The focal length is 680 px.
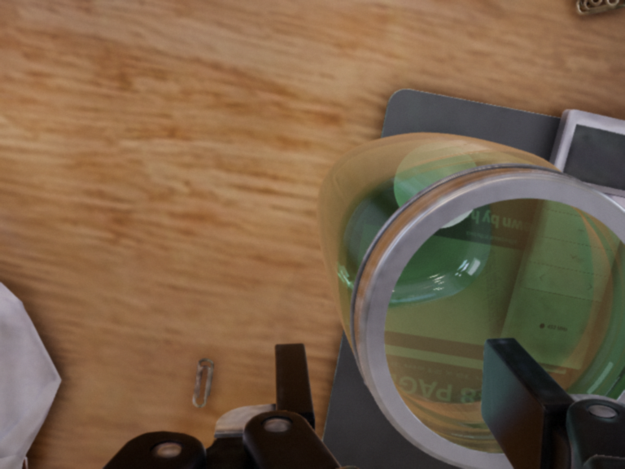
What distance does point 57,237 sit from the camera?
1.143 feet

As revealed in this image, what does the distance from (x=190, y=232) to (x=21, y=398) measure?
11.9 centimetres

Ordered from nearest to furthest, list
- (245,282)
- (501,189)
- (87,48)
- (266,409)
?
(266,409) < (501,189) < (87,48) < (245,282)

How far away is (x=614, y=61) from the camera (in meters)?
0.348

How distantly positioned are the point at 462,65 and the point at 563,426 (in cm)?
24.8

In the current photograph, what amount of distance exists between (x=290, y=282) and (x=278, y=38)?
0.124 metres

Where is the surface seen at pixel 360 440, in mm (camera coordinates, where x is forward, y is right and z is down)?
(377, 26, 114)

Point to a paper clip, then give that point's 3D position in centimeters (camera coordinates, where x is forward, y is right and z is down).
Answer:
(200,370), at (36.6, -6.0, 7.3)

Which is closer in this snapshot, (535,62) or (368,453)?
(535,62)

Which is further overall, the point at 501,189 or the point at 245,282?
the point at 245,282

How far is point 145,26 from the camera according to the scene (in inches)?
12.99

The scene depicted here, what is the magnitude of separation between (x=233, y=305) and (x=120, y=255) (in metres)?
0.064

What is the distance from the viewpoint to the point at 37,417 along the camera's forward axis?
0.353 meters

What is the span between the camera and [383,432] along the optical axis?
37.7 cm

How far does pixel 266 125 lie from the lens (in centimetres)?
34.3

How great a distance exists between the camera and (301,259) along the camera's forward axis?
1.178 feet

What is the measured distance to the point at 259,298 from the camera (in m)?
0.362

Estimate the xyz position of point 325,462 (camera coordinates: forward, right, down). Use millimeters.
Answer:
(106, 2, 36)
